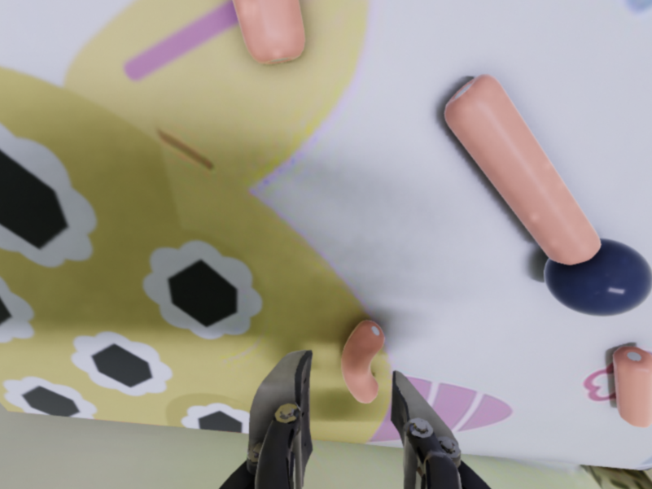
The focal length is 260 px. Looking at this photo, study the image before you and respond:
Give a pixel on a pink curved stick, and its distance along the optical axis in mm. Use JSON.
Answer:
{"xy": [352, 360], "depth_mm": 149}

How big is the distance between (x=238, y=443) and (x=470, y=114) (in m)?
0.317

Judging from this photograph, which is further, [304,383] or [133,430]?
[133,430]

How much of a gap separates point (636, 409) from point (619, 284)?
0.526ft

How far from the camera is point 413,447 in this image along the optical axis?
0.091 m

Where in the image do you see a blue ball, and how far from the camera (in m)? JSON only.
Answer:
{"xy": [598, 294], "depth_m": 0.095}

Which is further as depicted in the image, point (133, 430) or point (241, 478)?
point (133, 430)

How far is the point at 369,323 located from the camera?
14.8cm

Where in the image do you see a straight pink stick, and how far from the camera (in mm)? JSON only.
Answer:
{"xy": [475, 107], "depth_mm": 79}

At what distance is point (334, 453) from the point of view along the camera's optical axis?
0.801ft

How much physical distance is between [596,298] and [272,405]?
0.139m

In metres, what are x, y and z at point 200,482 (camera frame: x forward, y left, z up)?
(0.227, 0.103, -0.205)

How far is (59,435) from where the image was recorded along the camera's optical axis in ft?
0.831

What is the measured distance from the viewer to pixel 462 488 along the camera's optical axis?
0.280 ft

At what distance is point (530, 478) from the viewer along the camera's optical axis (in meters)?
0.229

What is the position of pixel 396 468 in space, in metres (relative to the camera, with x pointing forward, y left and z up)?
(0.234, -0.071, -0.211)

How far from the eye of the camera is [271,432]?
0.292 feet

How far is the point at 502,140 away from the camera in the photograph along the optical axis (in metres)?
0.081

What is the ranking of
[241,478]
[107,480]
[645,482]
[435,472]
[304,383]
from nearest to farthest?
[435,472], [241,478], [304,383], [107,480], [645,482]

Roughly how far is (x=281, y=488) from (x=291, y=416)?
0.083 feet
